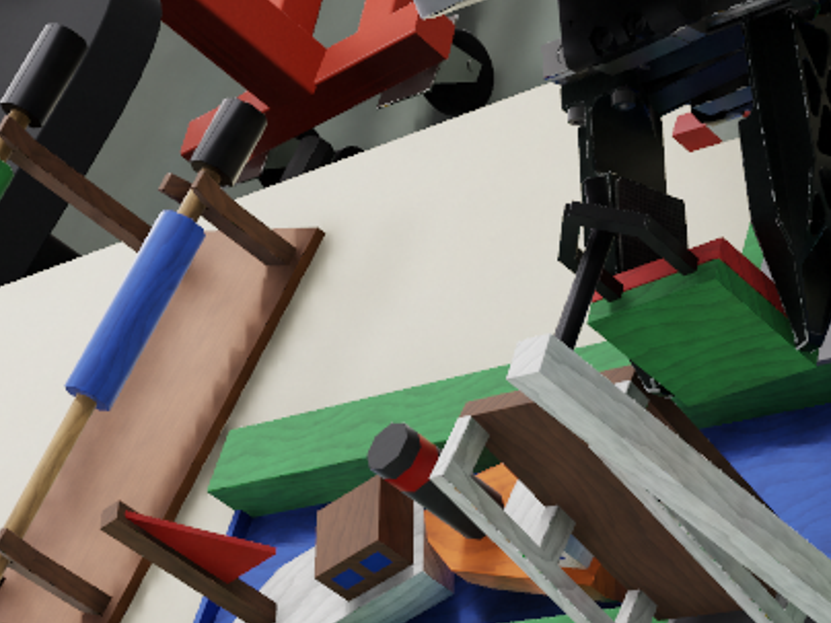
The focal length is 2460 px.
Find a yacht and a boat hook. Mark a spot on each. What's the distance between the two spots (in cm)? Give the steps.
Yacht: at (348, 570), depth ≈ 77.4 cm
Boat hook: at (151, 266), depth ≈ 93.5 cm
Difference in the image plane ≈ 13.3 cm
Depth difference = 93.5 − 77.4 = 16.1 cm
Distance = √(difference in the image plane² + depth difference²) = √(13.3² + 16.1²) = 20.9 cm
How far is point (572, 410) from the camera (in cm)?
52.4
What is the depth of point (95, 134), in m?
2.078
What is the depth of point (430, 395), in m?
0.815
